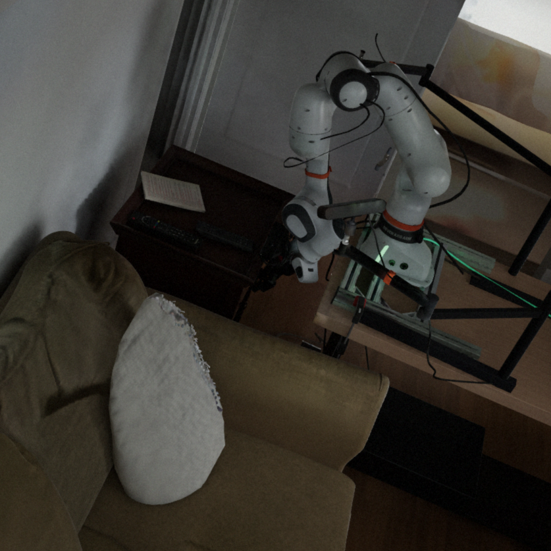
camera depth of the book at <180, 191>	2.80 m
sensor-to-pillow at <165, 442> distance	2.07 m
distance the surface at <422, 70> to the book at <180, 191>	0.86 m
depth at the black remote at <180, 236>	2.62 m
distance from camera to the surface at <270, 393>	2.28 m
